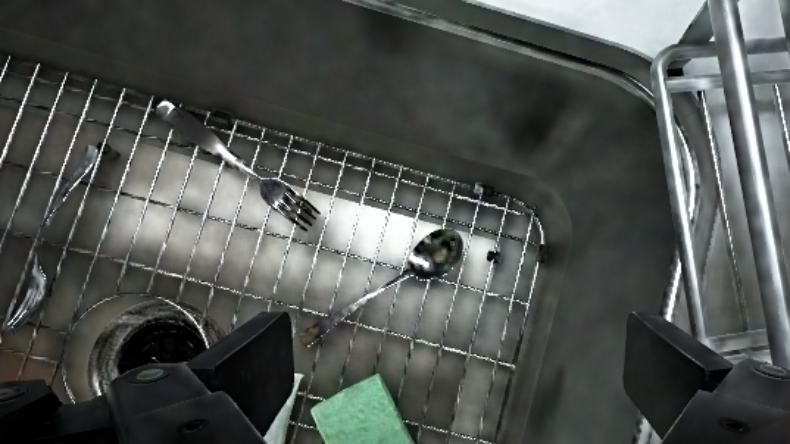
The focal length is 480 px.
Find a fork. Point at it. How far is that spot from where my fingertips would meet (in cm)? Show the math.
Where the fingertips would meet: at (458, 330), depth ~ 13.6 cm
Fork: at (177, 116), depth ~ 44.9 cm
Forward = object depth - fingertip depth = 44.9 - 13.6 = 31.3 cm
Right of the fingertips ~ -26.0 cm
Down from the fingertips ~ -15.7 cm
Distance = sqrt(forward**2 + right**2 + down**2) = sqrt(31.3**2 + (-26.0)**2 + (-15.7)**2) = 43.6 cm
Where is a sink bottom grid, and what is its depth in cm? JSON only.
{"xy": [492, 258], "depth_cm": 45.7}
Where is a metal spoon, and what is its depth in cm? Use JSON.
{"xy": [437, 259], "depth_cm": 45.1}
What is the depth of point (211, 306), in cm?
46.3
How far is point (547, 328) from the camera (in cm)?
44.1
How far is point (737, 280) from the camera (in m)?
0.221
